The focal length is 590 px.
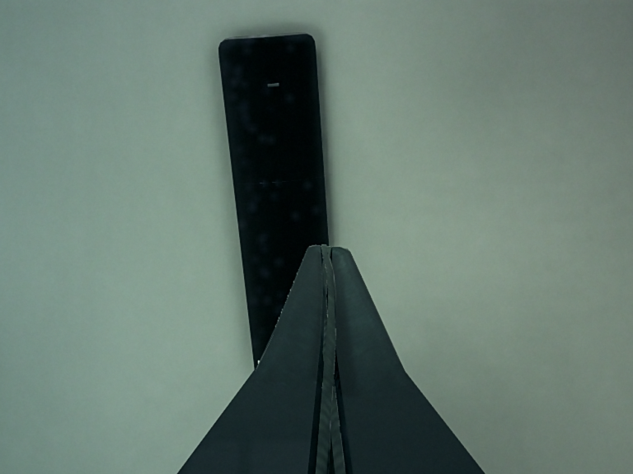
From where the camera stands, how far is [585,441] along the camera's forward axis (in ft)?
0.92

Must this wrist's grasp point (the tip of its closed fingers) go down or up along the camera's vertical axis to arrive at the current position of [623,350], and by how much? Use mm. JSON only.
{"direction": "down", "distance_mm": 45}

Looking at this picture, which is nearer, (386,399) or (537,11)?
(386,399)

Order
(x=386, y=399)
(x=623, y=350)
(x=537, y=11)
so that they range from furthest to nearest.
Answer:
1. (x=623, y=350)
2. (x=537, y=11)
3. (x=386, y=399)

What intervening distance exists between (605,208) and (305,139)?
0.13 metres

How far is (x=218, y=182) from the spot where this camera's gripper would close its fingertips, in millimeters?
138

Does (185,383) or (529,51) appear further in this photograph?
(185,383)

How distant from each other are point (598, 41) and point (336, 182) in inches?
4.53

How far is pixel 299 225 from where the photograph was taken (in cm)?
22.6

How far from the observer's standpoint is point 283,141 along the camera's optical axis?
0.22 meters

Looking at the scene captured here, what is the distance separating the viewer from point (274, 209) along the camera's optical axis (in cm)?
22.3

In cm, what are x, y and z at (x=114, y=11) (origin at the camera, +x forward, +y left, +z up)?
(21.1, 7.3, 8.1)

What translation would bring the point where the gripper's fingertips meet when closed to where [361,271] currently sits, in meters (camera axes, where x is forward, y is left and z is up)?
(0.145, -0.018, -0.008)

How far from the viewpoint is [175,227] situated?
0.772ft

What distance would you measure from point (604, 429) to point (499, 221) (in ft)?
0.40

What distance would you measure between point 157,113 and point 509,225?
0.15 meters

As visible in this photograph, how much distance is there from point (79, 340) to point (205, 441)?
0.21 metres

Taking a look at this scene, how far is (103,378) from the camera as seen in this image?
0.826 feet

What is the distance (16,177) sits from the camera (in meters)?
0.23

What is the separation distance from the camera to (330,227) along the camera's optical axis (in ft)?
0.79

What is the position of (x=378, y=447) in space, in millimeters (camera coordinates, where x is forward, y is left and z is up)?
(57, -6, -20)

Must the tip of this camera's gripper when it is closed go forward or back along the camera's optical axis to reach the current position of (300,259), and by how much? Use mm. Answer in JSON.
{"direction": "forward", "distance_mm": 127}

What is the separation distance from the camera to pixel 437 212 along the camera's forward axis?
24.2cm

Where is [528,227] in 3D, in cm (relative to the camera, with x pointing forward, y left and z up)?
(24.7, -9.0, 0.4)

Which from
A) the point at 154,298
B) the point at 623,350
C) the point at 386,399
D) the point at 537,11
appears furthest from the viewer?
the point at 623,350

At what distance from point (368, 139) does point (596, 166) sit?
9.6 cm

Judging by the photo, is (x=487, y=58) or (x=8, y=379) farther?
(x=8, y=379)
